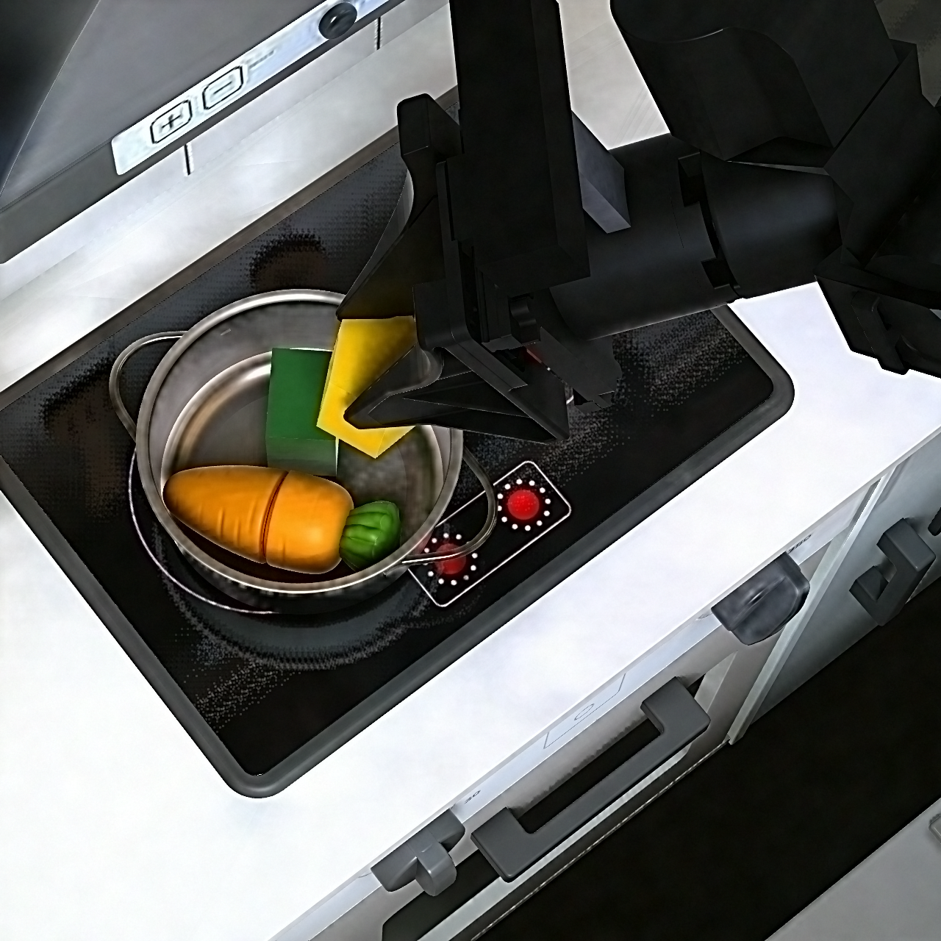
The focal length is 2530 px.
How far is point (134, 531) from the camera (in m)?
0.985
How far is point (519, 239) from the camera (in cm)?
70.6
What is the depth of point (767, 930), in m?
1.503
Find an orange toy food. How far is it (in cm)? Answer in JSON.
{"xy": [215, 491], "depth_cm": 95.8}
